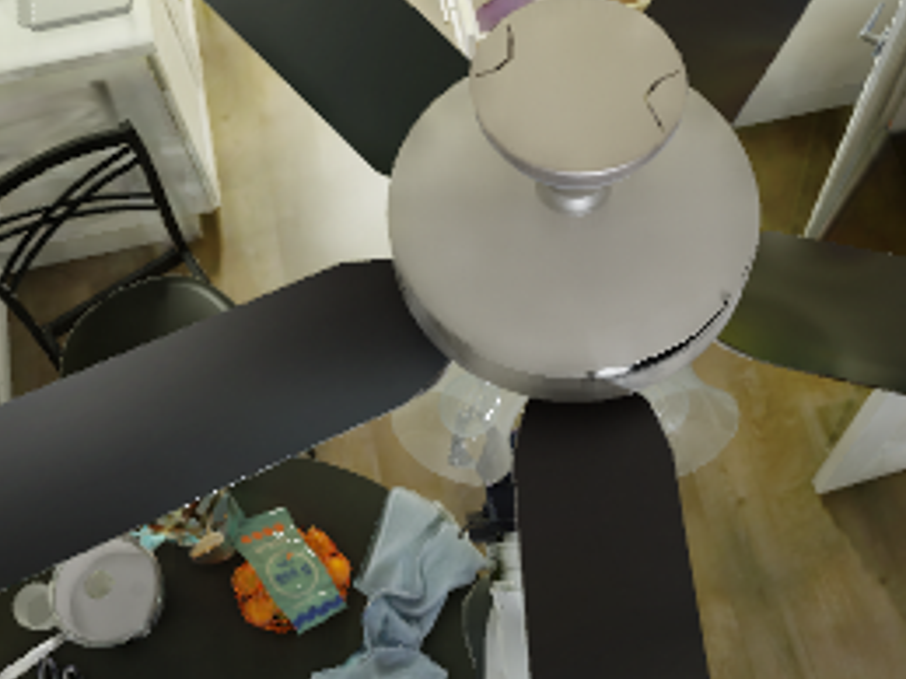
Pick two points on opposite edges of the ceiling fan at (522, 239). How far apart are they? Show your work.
Real size ≈ 28.5 cm
Opposite edges: (388, 244), (758, 232)
Size in the image = √((758 - 388)² + (244 - 232)²) = 370 px
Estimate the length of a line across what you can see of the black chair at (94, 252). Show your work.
Real size ≈ 41.1 cm
Opposite edges: (3, 304), (171, 209)
Size in the image = √((171 - 3)² + (304 - 209)²) = 193 px
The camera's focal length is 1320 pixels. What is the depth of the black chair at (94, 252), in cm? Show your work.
Depth = focal length · real size / size in the image = 1320 · 41.1 / 193 = 281.1 cm
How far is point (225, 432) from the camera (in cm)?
107.4
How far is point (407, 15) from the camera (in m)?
1.23
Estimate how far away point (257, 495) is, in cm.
250.4
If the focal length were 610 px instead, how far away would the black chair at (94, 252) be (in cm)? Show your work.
Depth = focal length · real size / size in the image = 610 · 41.1 / 193 = 129.9 cm
